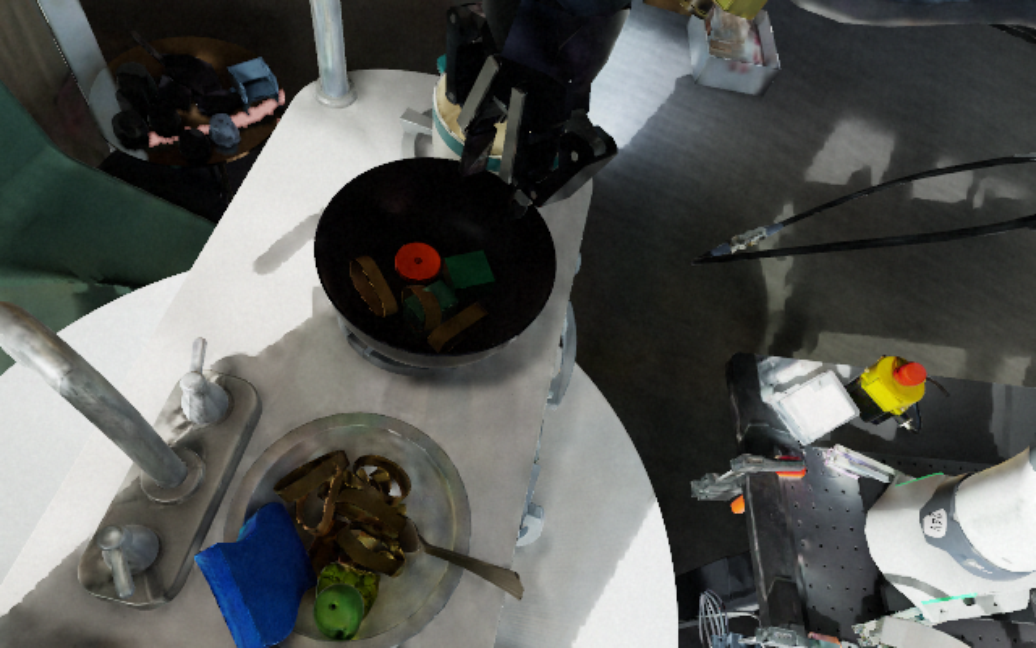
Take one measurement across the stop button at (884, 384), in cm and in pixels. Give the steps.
Actual span ≈ 10.5 cm
Endpoints: (874, 424), (893, 356)
Span in pixels = √((893 - 874)² + (424 - 356)²) = 71 px
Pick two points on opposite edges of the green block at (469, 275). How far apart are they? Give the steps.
Actual span ≈ 3.6 cm
Endpoints: (446, 281), (490, 270)
Span in pixels = √((490 - 446)² + (281 - 270)²) = 45 px
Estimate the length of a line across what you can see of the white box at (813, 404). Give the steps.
Actual span ≈ 7.7 cm
Endpoints: (801, 383), (828, 431)
Span in pixels = √((828 - 801)² + (431 - 383)²) = 55 px
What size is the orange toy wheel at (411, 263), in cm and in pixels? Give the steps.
Actual span ≈ 3.7 cm
Endpoints: (394, 263), (441, 263)
Span in pixels = 441 - 394 = 47 px
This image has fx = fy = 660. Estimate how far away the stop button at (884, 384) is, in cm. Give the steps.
Depth = focal length × actual span / span in pixels = 660 × 10.5 / 71 = 97.6 cm
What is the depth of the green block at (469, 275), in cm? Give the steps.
Depth = focal length × actual span / span in pixels = 660 × 3.6 / 45 = 52.8 cm
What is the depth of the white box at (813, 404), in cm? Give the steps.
Depth = focal length × actual span / span in pixels = 660 × 7.7 / 55 = 92.4 cm
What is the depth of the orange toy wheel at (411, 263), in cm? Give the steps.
Depth = focal length × actual span / span in pixels = 660 × 3.7 / 47 = 52.0 cm
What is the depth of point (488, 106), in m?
0.404
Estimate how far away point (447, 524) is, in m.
0.483
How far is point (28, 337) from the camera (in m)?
0.309
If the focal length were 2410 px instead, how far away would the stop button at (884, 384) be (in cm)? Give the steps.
Depth = focal length × actual span / span in pixels = 2410 × 10.5 / 71 = 356.4 cm
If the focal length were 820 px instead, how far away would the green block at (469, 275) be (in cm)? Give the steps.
Depth = focal length × actual span / span in pixels = 820 × 3.6 / 45 = 65.6 cm
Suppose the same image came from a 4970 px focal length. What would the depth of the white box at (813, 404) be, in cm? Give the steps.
Depth = focal length × actual span / span in pixels = 4970 × 7.7 / 55 = 695.8 cm
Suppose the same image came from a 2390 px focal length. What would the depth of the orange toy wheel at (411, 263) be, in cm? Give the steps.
Depth = focal length × actual span / span in pixels = 2390 × 3.7 / 47 = 188.1 cm
